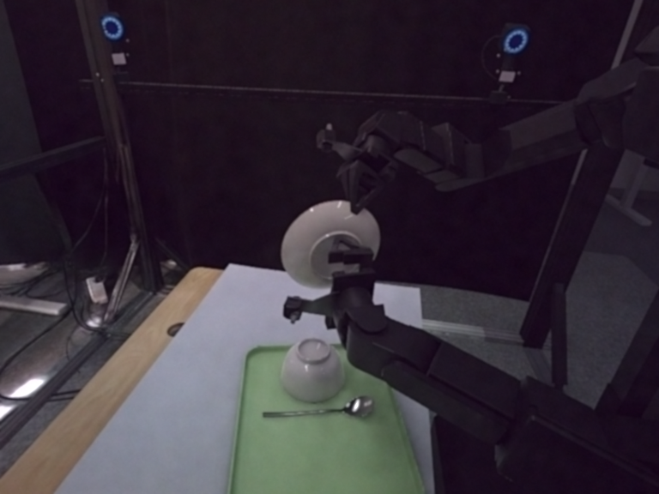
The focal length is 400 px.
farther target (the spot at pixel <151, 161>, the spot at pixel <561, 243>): spot at pixel <151, 161>
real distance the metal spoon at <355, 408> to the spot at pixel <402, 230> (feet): 4.9
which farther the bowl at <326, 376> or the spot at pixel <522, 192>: spot at pixel <522, 192>
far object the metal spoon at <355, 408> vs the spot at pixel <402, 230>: spot at pixel <402, 230>
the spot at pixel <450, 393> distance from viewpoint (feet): 1.5
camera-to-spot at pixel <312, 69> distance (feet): 5.6
